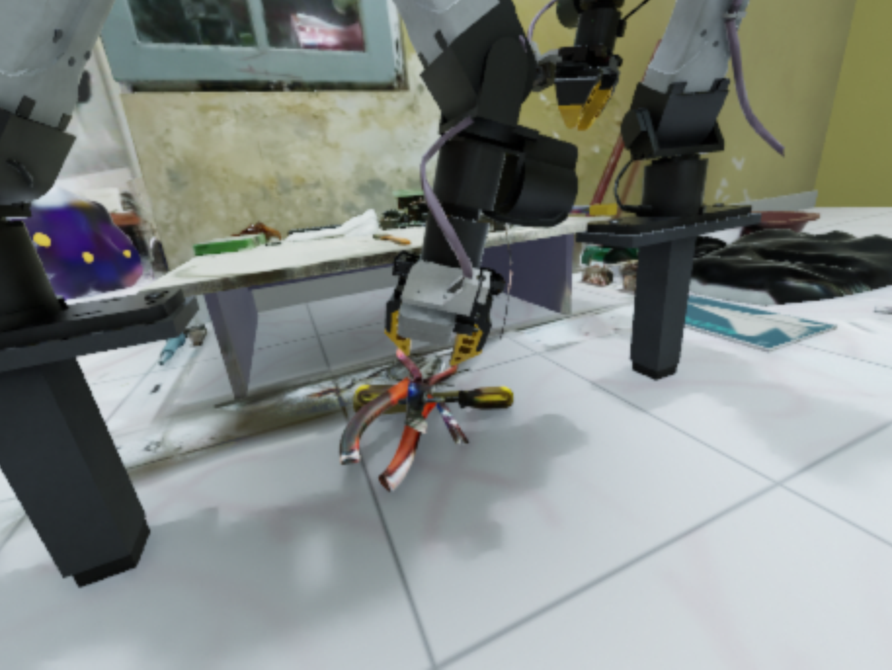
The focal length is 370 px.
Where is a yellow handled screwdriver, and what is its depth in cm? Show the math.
Position in the image: (485, 395)
Endpoints: (443, 398), (512, 398)
Span in the image = 512 − 443 = 69 px
True span ≈ 8.5 cm
Depth = focal length × true span ÷ span in the image = 370 × 8.5 ÷ 69 = 45.6 cm
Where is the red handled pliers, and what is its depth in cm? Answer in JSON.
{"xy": [416, 391], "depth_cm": 41.7}
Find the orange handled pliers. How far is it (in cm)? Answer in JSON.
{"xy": [383, 401], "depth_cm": 41.4}
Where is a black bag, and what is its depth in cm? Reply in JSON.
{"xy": [793, 274], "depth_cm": 68.9}
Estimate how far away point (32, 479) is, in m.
0.251
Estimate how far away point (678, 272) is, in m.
0.444
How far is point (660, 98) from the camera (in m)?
0.392
